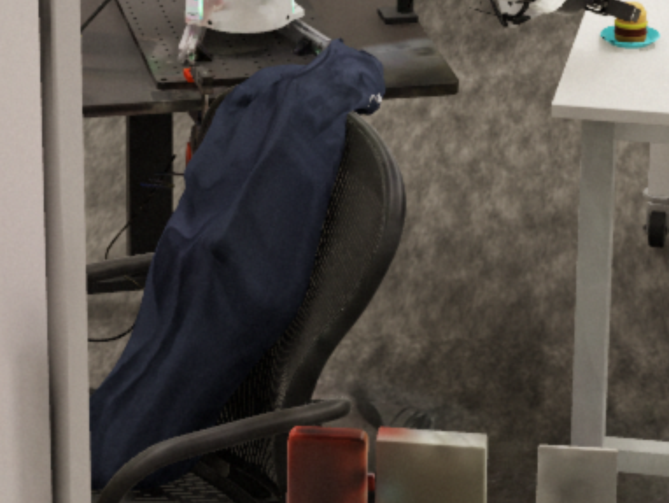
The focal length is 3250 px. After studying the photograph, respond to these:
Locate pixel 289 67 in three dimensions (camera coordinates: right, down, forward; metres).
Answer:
(-0.062, -0.257, 4.540)

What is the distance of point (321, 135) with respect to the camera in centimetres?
440.1

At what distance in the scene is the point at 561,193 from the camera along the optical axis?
671.5 cm

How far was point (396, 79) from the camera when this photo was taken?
4.977 meters

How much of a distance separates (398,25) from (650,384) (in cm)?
102.0

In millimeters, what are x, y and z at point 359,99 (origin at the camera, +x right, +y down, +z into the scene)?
(35, -208, 4421)

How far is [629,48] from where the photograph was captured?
16.845ft

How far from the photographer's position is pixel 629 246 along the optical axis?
646.4 cm

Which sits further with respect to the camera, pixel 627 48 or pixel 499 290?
pixel 499 290

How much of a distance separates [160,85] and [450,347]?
4.180 ft

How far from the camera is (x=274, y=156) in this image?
14.474 feet

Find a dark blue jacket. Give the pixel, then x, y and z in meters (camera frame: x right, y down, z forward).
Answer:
(267, 202), at (-0.092, -0.067, 4.407)

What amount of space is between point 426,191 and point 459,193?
69 mm

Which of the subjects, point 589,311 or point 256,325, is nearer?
point 256,325

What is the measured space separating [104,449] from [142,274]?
1623 mm

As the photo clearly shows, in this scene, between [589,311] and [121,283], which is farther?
[121,283]

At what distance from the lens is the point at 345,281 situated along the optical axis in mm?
4297

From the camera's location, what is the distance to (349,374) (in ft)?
19.385
